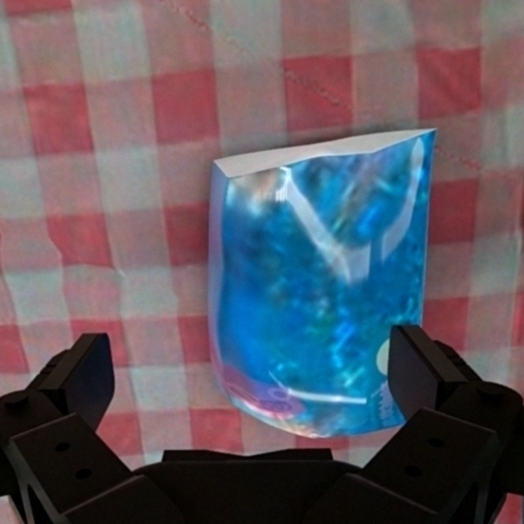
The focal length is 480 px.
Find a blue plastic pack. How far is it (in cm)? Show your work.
Pixel: (319, 304)
Endpoints: (301, 434), (325, 142)
Size in the image = sqrt((325 - 301)^2 + (434 - 142)^2) = 293 px
Actual size ≈ 13.0 cm
Distance from the camera = focal length * actual size / size in the image = 480 * 13.0 / 293 = 21.3 cm
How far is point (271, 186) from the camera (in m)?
0.18
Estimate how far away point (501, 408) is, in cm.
9.5
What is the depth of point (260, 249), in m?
0.20
